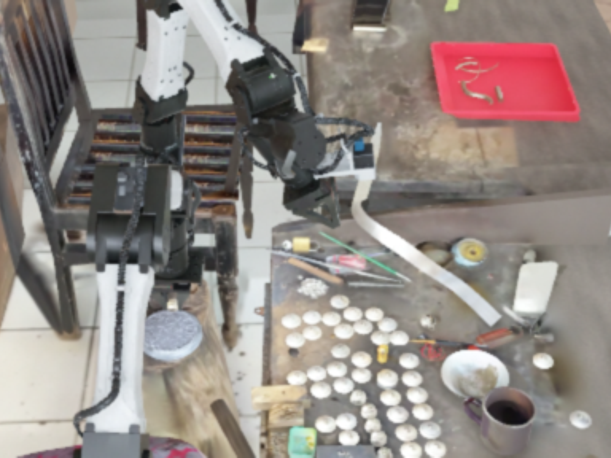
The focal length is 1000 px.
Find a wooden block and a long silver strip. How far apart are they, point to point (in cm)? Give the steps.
Wooden block: at (291, 414), depth ~ 135.2 cm
Long silver strip: at (412, 255), depth ~ 156.0 cm
Difference in the image plane ~ 28.4 cm
Depth difference = 156.0 - 135.2 = 20.8 cm
Straight-line distance = sqrt(difference in the image plane**2 + depth difference**2) = sqrt(28.4**2 + 20.8**2) = 35.2 cm
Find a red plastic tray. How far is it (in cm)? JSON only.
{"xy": [486, 94], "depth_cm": 193.5}
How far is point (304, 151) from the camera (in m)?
1.36
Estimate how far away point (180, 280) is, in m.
1.53
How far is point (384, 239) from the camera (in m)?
1.57
